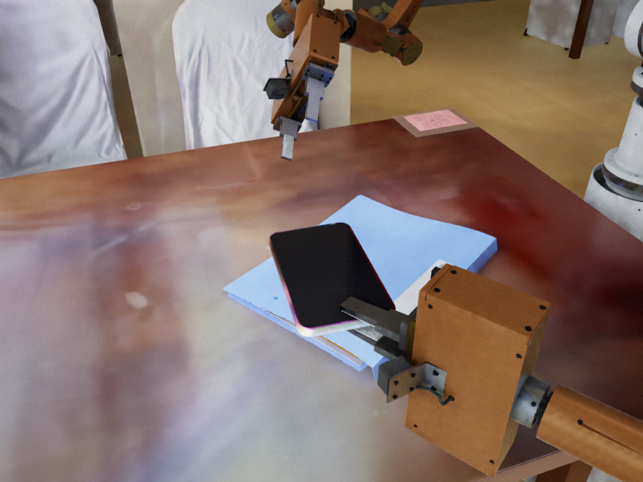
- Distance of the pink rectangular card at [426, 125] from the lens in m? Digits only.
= 1.197
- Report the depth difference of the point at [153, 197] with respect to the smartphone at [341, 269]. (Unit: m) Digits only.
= 0.405
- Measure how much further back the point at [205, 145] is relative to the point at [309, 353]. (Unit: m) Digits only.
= 1.030
